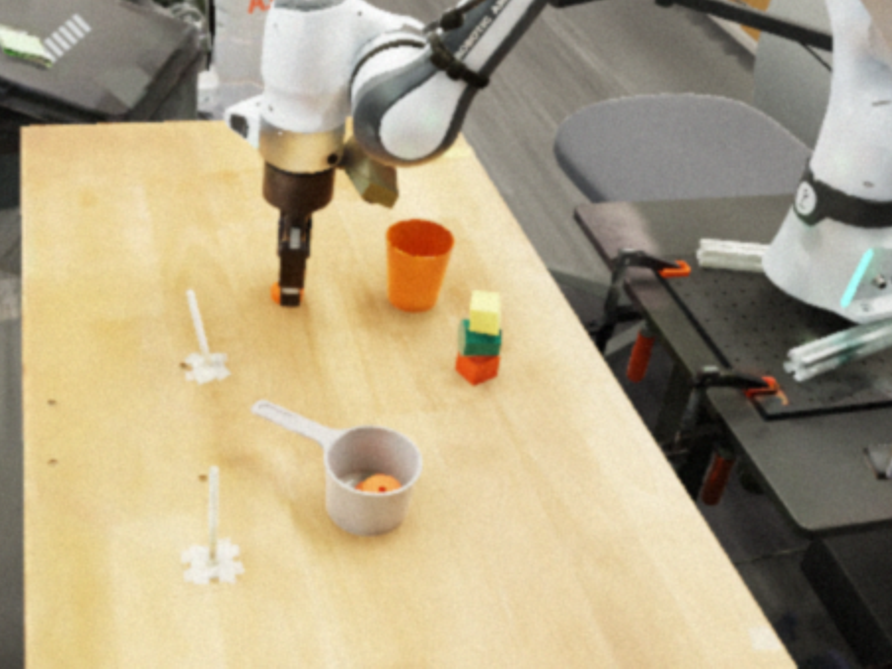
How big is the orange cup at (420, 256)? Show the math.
True size ≈ 10.5 cm
Opposite edges: (420, 219), (420, 311)
Size in the image = 311 − 219 = 92 px
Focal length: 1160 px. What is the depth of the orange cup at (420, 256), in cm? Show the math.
Distance = focal length × true size / size in the image = 1160 × 10.5 / 92 = 132.4 cm
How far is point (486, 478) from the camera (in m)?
1.099
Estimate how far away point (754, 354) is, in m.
1.337
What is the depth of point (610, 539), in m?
1.054
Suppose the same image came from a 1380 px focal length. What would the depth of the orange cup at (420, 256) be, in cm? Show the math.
Distance = focal length × true size / size in the image = 1380 × 10.5 / 92 = 157.5 cm
